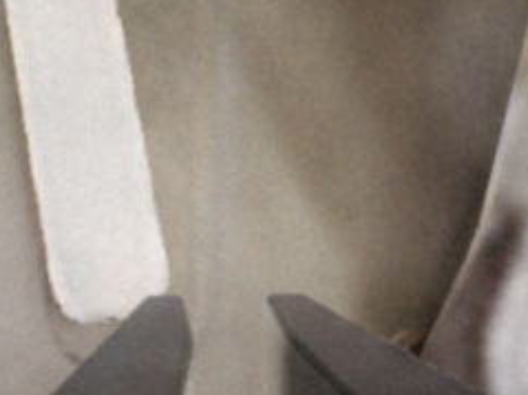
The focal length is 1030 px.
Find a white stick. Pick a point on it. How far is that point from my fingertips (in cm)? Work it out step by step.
Where the fingertips would meet: at (222, 344), depth ≈ 10.9 cm
White stick: at (80, 159), depth ≈ 15.9 cm
Ahead = object depth − fingertip depth = 15.9 − 10.9 = 5.0 cm
Right of the fingertips ≈ -1.7 cm
Down from the fingertips ≈ -1.8 cm
Straight-line distance = √(ahead² + right² + down²) = √(5.0² + (-1.7)² + (-1.8)²) = 5.6 cm
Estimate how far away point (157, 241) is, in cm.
15.6
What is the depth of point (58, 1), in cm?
16.5
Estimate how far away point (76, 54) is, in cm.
16.3
